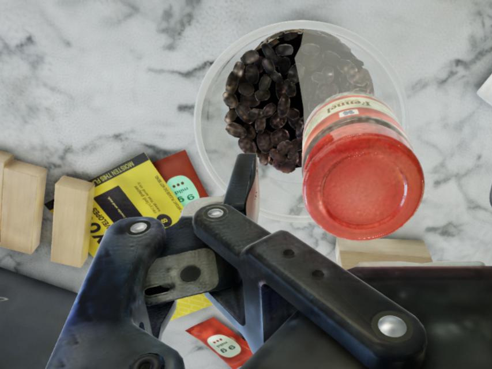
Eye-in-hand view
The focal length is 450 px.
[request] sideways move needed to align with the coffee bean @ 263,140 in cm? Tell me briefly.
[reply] 4.6 cm to the left.
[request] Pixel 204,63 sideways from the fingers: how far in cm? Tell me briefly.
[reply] Around 9.2 cm to the left.
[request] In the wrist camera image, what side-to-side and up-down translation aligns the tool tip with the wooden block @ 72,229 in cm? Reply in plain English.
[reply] 20.4 cm to the left and 12.6 cm down, then it's aligned.
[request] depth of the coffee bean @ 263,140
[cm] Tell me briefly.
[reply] Somewhere near 24.2 cm.
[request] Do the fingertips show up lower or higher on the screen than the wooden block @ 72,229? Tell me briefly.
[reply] The fingertips are higher in the shot.
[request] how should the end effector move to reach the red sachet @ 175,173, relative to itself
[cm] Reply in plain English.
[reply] Should be 12.1 cm to the left, 8.3 cm down and 15.0 cm forward.
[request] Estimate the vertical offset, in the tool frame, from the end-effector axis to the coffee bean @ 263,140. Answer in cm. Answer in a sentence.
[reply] The up/down move of the end effector in its own frame that lines it up with the coffee bean @ 263,140 is 2.1 cm down.
